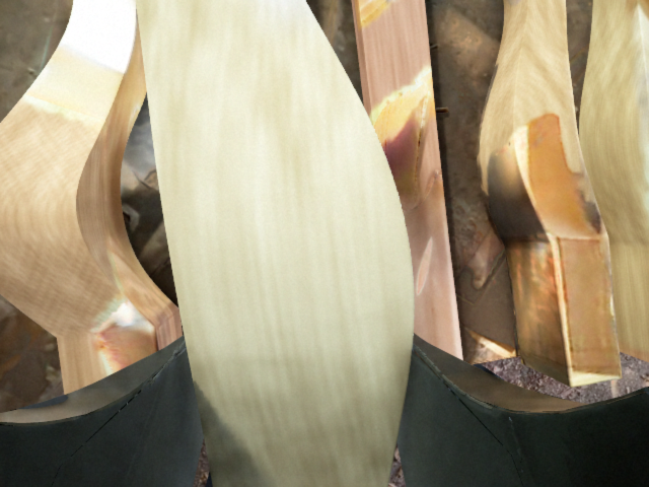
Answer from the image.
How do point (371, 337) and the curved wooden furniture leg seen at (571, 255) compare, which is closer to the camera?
point (371, 337)
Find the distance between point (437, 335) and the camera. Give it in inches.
12
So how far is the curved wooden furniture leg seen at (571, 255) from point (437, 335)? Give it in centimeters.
11
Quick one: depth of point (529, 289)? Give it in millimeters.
298
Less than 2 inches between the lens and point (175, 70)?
no
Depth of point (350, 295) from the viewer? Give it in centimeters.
10
